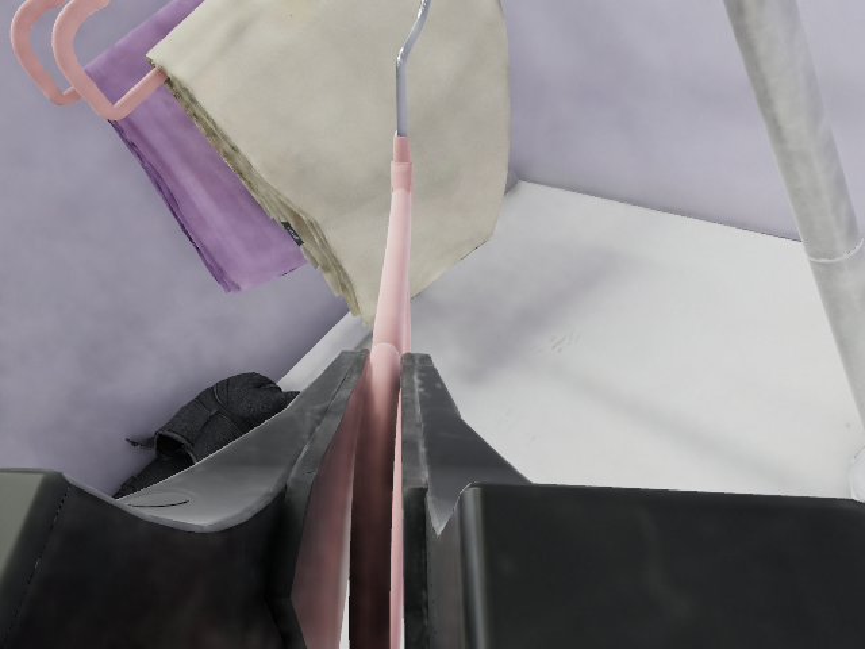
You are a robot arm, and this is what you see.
Left of the end effector or right of it, where's the pink hanger at (x=61, y=43)? left
Camera-to-pink hanger at (x=61, y=43) range, in centimetres? A rough figure will do. Number only. 48
